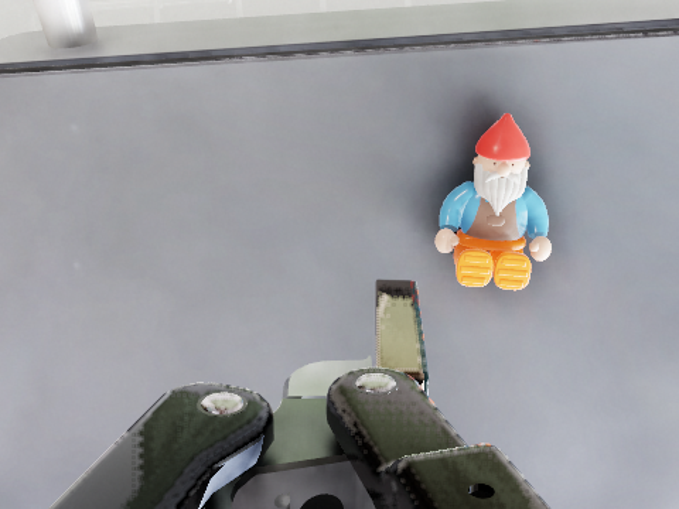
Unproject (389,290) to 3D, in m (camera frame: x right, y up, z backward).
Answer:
(0.008, -0.006, -0.154)

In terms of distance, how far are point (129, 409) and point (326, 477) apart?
0.140 meters

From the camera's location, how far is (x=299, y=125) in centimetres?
21.6

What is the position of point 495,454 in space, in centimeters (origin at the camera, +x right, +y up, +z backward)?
(1.6, -2.0, -9.7)

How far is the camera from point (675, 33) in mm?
206

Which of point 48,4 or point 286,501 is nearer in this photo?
point 286,501

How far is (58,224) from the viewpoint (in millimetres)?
226

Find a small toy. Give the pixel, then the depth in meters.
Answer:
[502,200], 0.209 meters

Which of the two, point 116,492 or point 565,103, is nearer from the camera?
point 116,492

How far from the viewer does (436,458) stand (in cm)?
9.6

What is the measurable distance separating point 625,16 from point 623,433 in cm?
9.9

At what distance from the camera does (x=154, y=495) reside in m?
0.096

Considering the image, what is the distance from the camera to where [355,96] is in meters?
0.213

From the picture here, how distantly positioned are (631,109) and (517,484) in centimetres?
13.9

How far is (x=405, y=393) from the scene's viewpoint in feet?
0.380

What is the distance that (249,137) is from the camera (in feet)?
0.712

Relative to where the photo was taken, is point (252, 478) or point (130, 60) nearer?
point (252, 478)

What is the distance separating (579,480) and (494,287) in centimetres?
5.6
